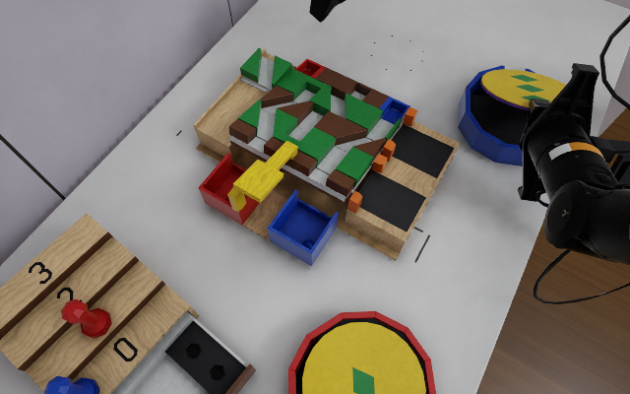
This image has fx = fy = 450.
Along the viewing direction, how far away is the red pawn at (94, 325)? In cm, please. Just the number.
44.9
Would pixel (124, 9) be more than 100 cm from the camera in this shot?
no
Where along the depth axis is the green block at (353, 166), counting from the camera? In cm, please. Just the number.
54.1
Find the depth of the maze at (277, 197). In cm, please. Just the number.
60.0
Which is nearer to the camera, would you say: pixel (398, 333) or the slant tile at (260, 66)?
pixel (398, 333)
